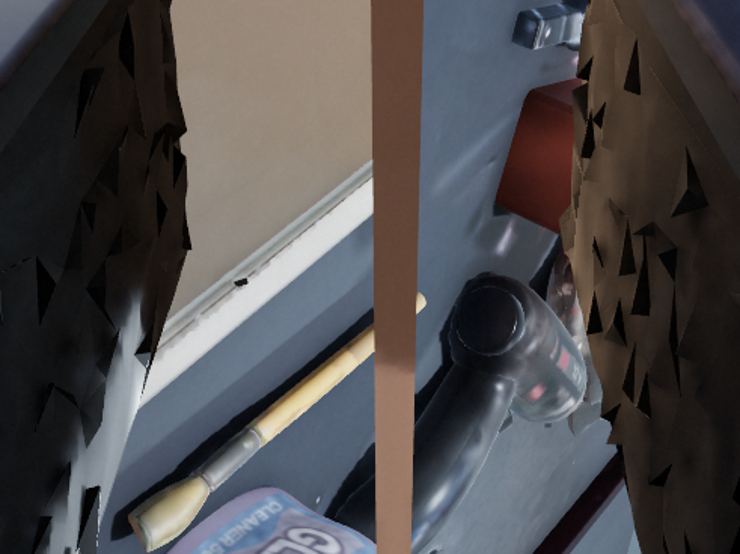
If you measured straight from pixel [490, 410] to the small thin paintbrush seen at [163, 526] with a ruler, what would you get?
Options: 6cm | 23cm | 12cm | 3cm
23cm
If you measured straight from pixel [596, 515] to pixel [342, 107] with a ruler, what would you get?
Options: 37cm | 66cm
66cm
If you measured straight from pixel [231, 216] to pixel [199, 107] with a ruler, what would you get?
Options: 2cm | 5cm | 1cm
5cm
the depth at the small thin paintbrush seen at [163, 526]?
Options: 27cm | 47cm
47cm
